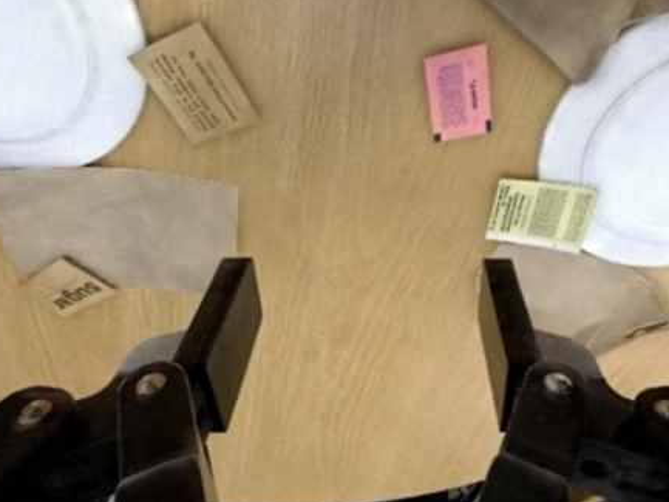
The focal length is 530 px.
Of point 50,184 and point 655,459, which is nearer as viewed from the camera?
point 655,459

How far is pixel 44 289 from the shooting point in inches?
16.60

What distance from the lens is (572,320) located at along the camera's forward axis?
15.67 inches

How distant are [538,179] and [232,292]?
24.9cm

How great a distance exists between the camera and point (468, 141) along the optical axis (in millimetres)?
307

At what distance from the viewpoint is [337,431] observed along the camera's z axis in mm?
533

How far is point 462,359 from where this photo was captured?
44.4cm

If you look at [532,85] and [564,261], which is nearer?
[532,85]

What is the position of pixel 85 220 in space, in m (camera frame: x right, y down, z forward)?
(-0.163, -0.022, 0.376)

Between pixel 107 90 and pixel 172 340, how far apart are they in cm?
23.0

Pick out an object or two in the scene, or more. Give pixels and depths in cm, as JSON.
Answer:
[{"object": "brown napkin", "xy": [37, 206], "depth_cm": 36.9}, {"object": "pink packet", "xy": [468, 71], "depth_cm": 27.4}, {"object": "tan packet", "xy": [189, 90], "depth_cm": 29.9}, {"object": "pale green packet", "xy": [552, 221], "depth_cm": 32.9}]

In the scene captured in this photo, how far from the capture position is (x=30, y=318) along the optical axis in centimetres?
45.4

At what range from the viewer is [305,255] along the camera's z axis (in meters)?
0.38

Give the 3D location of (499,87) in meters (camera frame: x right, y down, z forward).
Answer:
(0.093, -0.092, 0.283)

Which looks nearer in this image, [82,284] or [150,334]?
[82,284]

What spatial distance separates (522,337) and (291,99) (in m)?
0.23

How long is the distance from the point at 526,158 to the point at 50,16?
0.878 ft

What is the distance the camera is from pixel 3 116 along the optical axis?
31.8 cm
